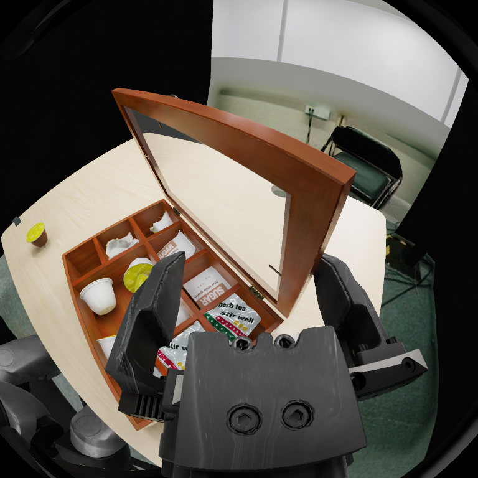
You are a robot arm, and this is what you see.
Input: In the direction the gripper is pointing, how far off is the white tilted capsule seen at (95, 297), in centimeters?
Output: 4.5
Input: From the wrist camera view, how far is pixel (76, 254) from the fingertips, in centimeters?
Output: 28.7
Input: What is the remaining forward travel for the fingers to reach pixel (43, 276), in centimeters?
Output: 9.0
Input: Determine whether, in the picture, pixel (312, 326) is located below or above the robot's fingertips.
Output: below
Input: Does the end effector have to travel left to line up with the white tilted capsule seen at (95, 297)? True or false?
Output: true
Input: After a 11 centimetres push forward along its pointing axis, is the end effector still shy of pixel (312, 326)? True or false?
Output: false
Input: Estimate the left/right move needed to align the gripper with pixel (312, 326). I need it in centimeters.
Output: right 9.3
